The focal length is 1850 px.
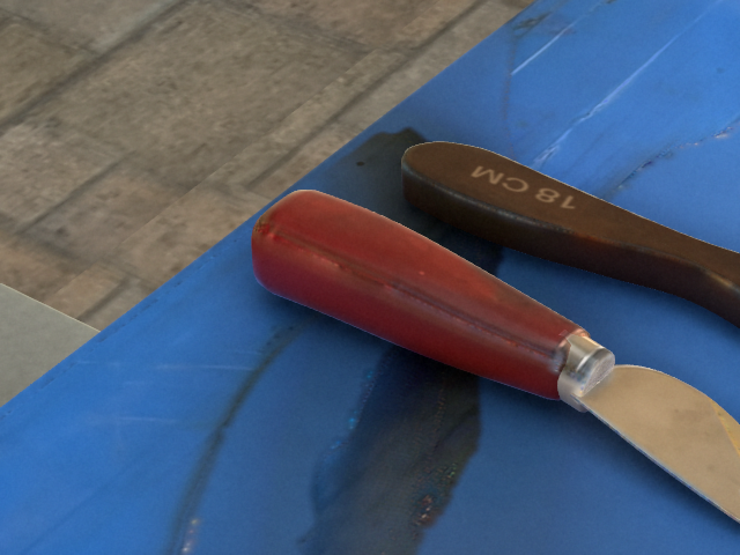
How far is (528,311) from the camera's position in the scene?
1.637 feet

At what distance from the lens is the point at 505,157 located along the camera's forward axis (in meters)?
0.57

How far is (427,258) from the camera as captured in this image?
0.51m

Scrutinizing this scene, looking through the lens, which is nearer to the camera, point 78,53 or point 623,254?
point 623,254

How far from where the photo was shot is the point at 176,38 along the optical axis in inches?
67.83

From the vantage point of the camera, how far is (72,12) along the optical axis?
5.808 ft

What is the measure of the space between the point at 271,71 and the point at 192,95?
0.08 m

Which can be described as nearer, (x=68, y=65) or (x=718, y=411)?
(x=718, y=411)

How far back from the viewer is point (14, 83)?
1.68 m

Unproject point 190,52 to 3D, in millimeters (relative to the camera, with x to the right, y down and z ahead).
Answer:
(-166, -207, 1703)

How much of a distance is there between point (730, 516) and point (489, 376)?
0.253 ft

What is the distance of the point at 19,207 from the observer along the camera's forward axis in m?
1.52

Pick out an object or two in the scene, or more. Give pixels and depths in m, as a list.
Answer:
- dark wooden shoe brush [561, 226]: 0.542 m
- red handled knife [408, 276]: 0.508 m

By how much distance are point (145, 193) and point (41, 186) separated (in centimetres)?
9.0

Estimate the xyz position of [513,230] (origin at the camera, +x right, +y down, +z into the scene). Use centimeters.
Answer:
(4.3, -1.4, 55.0)

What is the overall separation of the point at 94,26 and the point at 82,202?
11.21 inches

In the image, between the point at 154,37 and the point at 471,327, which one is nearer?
the point at 471,327

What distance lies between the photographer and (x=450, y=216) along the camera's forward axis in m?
0.56
